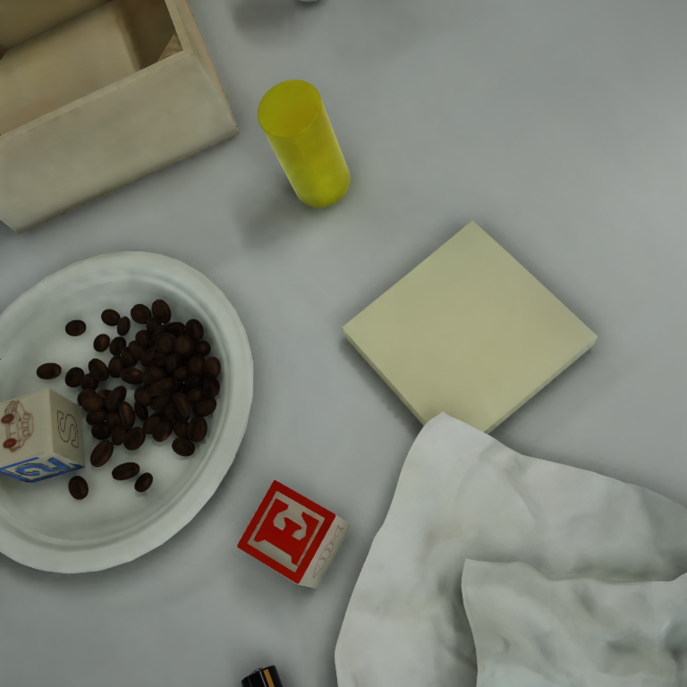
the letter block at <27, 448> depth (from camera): 0.330 meters
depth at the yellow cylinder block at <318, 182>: 0.358 meters
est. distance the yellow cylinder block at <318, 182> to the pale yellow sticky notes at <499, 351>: 0.116 meters
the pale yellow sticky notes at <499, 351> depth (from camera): 0.319 meters
